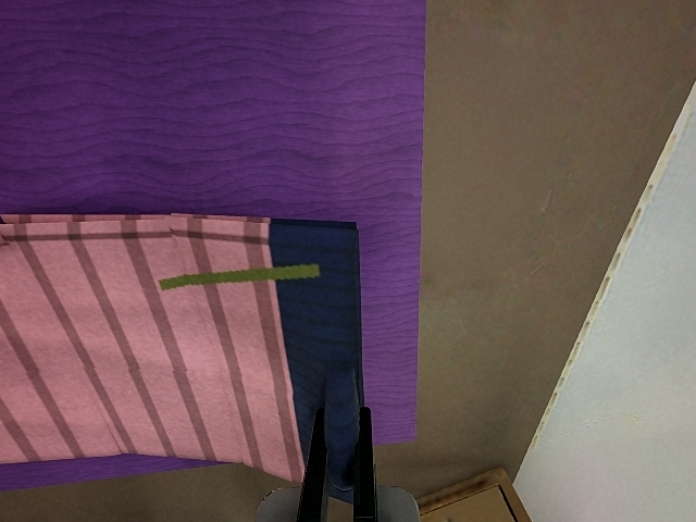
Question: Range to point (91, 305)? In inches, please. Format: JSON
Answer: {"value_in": 5.4}

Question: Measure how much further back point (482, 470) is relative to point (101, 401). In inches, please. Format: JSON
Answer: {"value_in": 8.5}

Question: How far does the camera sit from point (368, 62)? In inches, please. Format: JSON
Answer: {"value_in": 4.5}

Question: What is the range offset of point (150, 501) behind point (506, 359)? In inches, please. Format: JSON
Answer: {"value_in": 2.4}

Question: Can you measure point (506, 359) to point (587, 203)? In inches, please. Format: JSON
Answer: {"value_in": 7.0}

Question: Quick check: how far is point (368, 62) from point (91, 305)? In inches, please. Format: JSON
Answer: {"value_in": 6.5}

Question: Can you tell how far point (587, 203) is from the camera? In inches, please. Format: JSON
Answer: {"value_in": 9.5}

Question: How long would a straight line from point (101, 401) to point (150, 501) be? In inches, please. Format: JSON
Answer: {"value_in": 12.8}

